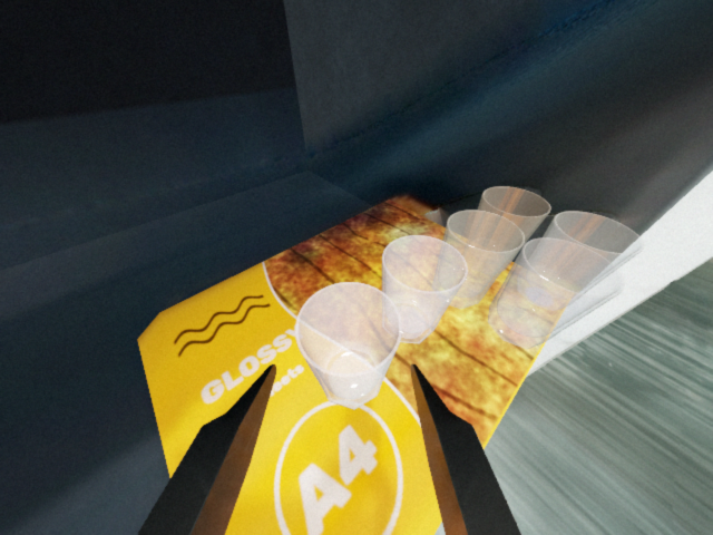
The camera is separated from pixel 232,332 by 18.3 centimeters.
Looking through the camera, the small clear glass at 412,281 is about 18.5 centimeters away.
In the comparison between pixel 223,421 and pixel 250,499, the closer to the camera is pixel 223,421.
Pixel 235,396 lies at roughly 15.1 centimeters from the camera.
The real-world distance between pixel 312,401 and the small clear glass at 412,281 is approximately 11.1 centimeters.
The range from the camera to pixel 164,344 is 17.9 centimeters.
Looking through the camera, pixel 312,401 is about 14.9 centimeters away.
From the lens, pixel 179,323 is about 18.9 centimeters away.
